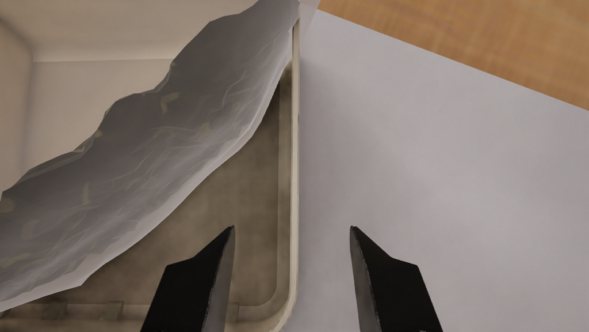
The point at (179,270) appears at a camera distance of 13 centimeters.
The distance of the point at (424,68) from the point at (381,160) is about 5 centimeters.
distance from the point at (179,270) to the point at (364,33) is roughly 18 centimeters
In camera coordinates, the point at (424,68) has a depth of 26 centimeters.
